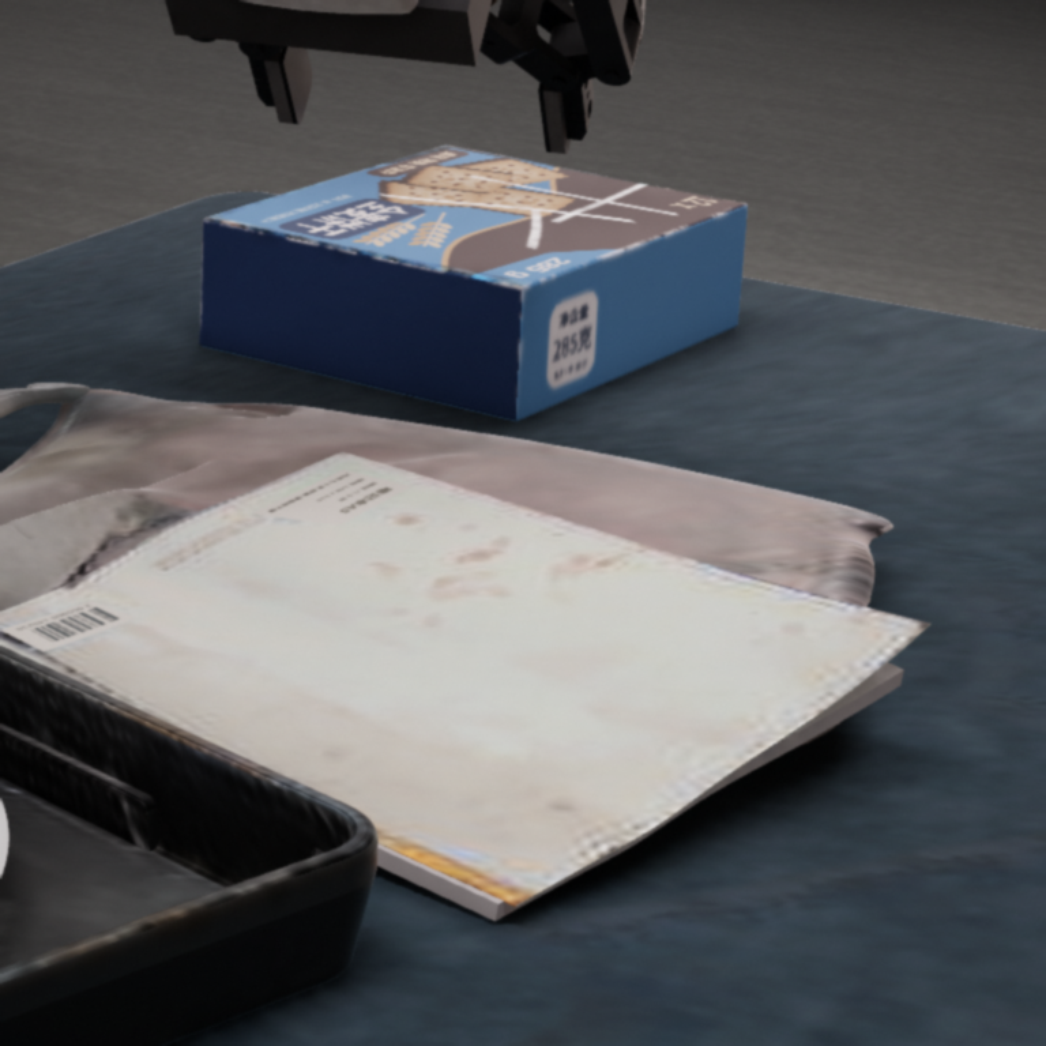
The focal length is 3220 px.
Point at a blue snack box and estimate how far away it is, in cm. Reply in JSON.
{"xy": [525, 273], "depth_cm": 113.8}
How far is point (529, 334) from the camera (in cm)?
113.1
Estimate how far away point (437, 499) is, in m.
0.943
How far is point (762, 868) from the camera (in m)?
0.801
